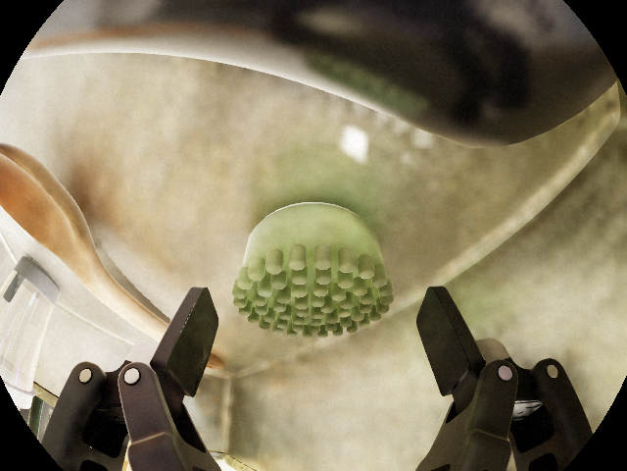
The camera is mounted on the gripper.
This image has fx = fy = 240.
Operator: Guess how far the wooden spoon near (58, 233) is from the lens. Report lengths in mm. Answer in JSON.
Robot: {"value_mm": 80}
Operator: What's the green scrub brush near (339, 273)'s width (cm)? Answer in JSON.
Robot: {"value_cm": 4.8}
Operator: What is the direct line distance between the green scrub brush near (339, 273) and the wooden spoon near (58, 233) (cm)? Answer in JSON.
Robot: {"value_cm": 15.9}
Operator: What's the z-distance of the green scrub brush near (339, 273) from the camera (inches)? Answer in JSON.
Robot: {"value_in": 3.0}
